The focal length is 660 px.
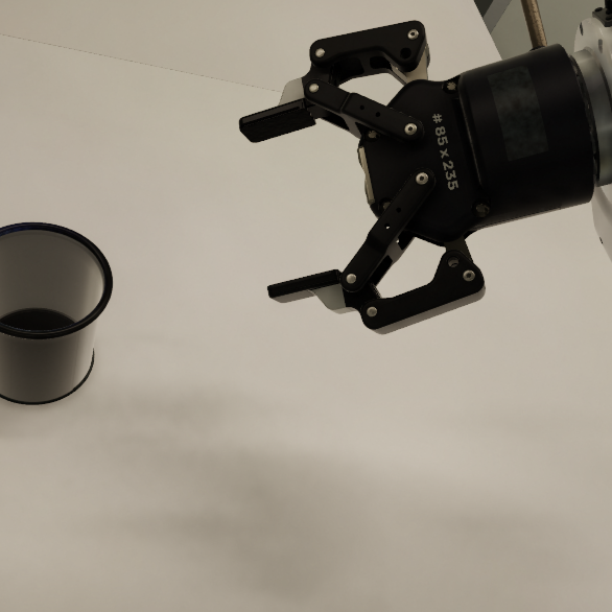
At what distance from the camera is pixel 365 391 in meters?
0.580

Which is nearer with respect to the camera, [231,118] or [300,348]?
[300,348]

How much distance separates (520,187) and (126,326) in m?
0.350

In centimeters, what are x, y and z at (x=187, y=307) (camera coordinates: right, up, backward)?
(-10.2, -0.1, -56.7)

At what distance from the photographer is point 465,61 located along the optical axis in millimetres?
986

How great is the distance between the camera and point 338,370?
583mm

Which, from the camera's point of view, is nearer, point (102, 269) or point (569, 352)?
point (102, 269)

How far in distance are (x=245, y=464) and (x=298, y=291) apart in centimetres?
22.0

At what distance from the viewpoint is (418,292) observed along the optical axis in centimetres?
30.8

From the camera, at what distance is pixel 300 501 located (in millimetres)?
501

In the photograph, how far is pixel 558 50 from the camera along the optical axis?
0.949 ft

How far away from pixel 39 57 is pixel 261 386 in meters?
0.422

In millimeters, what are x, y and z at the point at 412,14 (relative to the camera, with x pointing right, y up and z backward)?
(162, 447, -1015)

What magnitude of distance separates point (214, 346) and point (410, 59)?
0.305 m

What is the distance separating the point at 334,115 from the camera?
1.169ft

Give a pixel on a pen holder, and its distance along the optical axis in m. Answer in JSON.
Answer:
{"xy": [49, 344], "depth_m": 0.417}

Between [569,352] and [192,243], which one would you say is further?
[569,352]

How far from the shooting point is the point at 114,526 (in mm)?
447
